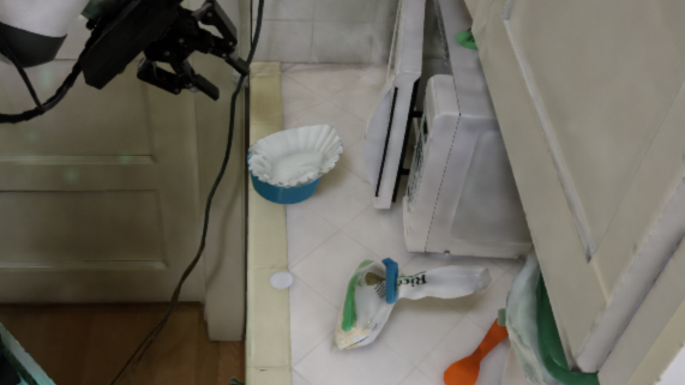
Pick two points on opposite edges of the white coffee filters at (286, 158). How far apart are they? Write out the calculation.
True span ≈ 13.3 cm
Edge pixels: (250, 164), (341, 149)
Span in pixels = √((341 − 250)² + (164 − 149)²) = 92 px
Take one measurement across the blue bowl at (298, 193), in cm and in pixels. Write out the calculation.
True span ≈ 9.0 cm
Edge pixels: (253, 186), (314, 191)
Span in pixels = √((314 − 253)² + (191 − 186)²) = 61 px
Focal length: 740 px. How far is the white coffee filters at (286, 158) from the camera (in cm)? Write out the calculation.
Distance from the camera = focal length × true span / span in pixels = 740 × 13.3 / 92 = 107.0 cm
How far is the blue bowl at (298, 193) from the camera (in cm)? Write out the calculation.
Distance from the camera = focal length × true span / span in pixels = 740 × 9.0 / 61 = 109.2 cm
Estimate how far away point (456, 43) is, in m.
0.95
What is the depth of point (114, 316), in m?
2.03
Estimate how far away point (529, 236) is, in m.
0.98
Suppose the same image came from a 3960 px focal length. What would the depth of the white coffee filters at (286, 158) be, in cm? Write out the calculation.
Distance from the camera = focal length × true span / span in pixels = 3960 × 13.3 / 92 = 572.5 cm
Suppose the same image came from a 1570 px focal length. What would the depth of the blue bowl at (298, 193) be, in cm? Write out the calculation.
Distance from the camera = focal length × true span / span in pixels = 1570 × 9.0 / 61 = 231.6 cm
